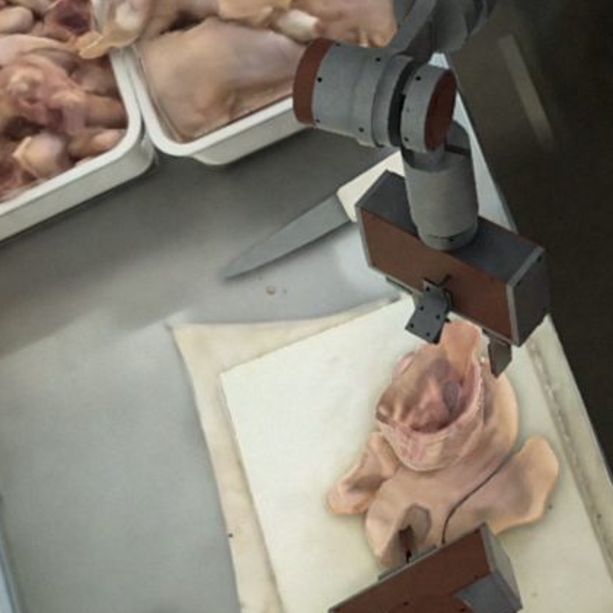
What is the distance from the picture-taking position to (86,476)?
1.948 meters

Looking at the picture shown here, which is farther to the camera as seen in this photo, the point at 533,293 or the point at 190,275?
the point at 190,275

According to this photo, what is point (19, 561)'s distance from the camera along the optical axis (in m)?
1.945

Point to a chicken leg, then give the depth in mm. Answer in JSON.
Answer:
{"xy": [185, 47], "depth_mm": 1894}

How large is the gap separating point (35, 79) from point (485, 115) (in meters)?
1.107

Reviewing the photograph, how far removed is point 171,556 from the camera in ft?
6.209

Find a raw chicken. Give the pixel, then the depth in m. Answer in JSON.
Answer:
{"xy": [497, 504], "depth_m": 1.764}

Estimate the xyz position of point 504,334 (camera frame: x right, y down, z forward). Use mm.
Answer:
(155, 22, 1627)

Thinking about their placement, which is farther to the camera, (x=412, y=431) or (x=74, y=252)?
(x=74, y=252)

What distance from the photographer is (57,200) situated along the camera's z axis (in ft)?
6.568

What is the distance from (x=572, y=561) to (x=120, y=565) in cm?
42.5

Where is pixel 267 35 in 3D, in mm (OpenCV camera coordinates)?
(-35, -243, 1868)

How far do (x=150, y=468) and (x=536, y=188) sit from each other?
42.97 inches

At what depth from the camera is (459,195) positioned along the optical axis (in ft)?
5.049

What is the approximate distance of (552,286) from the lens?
2813 mm

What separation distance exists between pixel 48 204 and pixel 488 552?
1.979ft

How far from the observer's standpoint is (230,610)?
6.089 feet

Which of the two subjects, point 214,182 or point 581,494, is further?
point 214,182

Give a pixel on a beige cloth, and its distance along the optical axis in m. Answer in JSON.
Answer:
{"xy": [252, 568], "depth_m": 1.859}

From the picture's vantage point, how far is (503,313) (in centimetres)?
160.3
